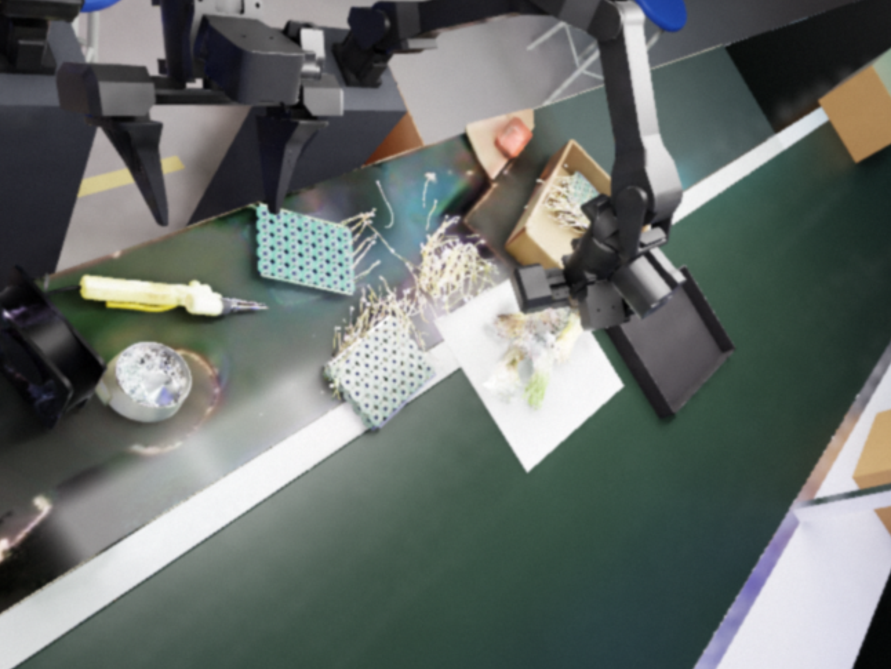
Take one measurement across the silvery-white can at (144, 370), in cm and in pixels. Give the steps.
Physical size ≈ 8.0 cm
Edges: (137, 343), (158, 420)
Size in pixels = √((158 − 137)² + (420 − 343)²) = 80 px
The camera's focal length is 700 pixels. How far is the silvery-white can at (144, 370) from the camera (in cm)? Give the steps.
Depth = focal length × physical size / size in pixels = 700 × 8.0 / 80 = 70.0 cm
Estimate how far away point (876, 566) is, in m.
1.45
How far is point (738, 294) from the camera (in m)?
1.47
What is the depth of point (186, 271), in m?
0.80
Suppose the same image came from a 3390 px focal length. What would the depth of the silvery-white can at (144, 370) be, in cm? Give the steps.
Depth = focal length × physical size / size in pixels = 3390 × 8.0 / 80 = 339.0 cm
